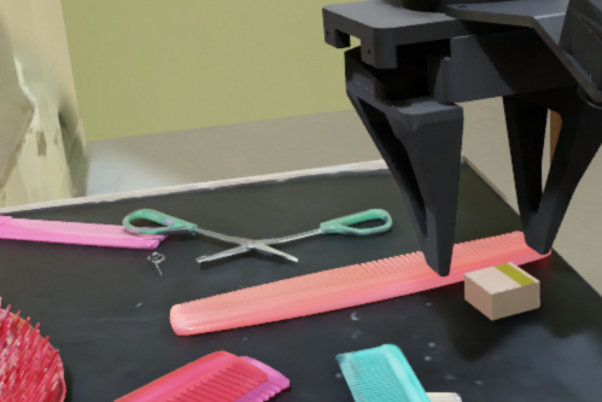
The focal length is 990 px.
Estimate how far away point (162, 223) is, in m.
0.600
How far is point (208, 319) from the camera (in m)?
0.472
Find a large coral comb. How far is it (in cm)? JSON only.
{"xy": [474, 256], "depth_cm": 52.7}
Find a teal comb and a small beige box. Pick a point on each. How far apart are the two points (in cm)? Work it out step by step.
Teal comb: at (395, 401), depth ≈ 39.2 cm
Small beige box: at (515, 289), depth ≈ 46.8 cm
Gap across the image ≈ 6.9 cm
Depth gap = 46.8 - 39.2 = 7.6 cm
Total distance = sqrt(gap across the image^2 + depth gap^2) = sqrt(6.9^2 + 7.6^2) = 10.3 cm
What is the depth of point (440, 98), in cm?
33.1
